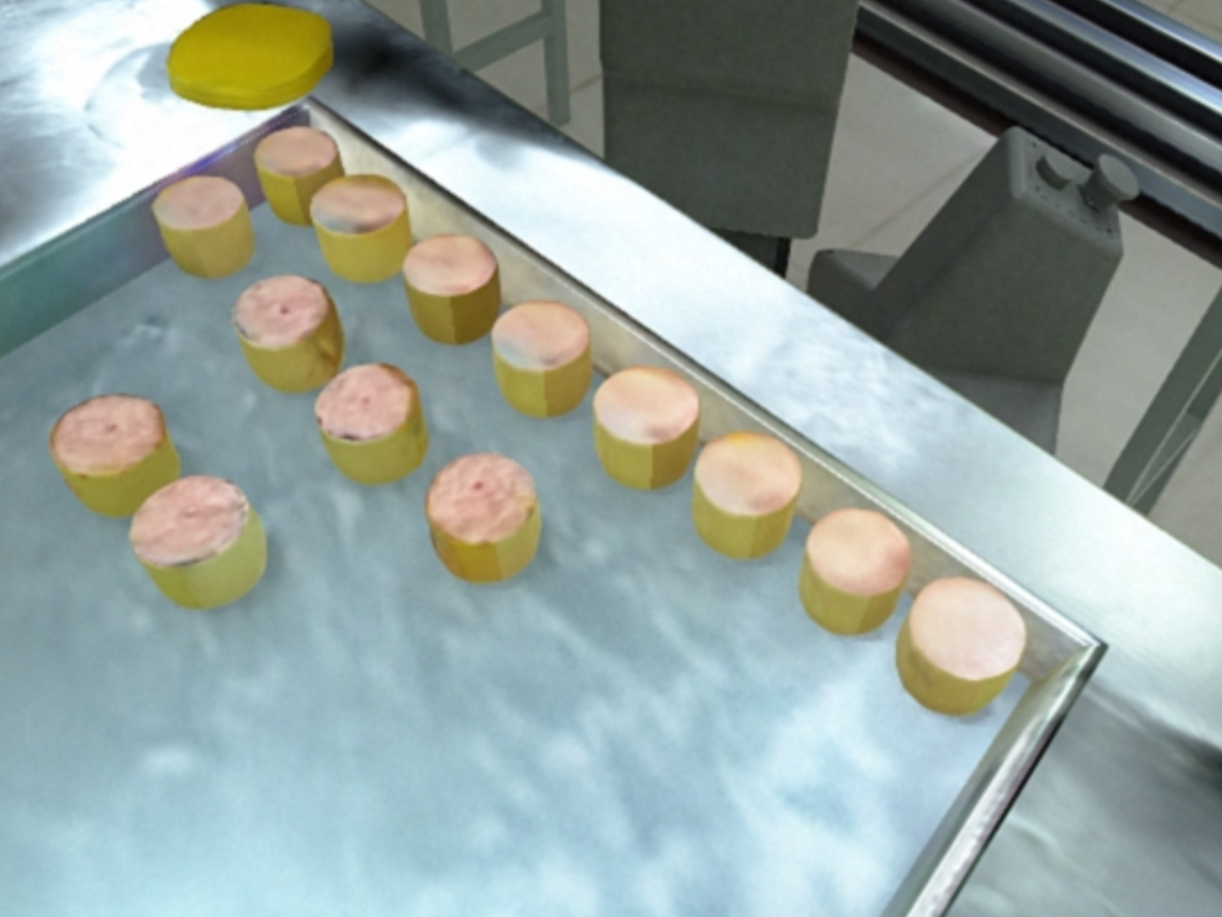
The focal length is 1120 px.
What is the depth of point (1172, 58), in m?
1.10
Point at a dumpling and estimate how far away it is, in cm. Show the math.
Location: (559, 378)
Edges: (542, 301), (542, 417)
Apparent span = 417 − 301 = 116 px
True span ≈ 4.6 cm
Distance = focal length × true span / apparent span = 1120 × 4.6 / 116 = 44.4 cm
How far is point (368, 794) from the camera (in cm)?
35.4
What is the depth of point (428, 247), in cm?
46.5
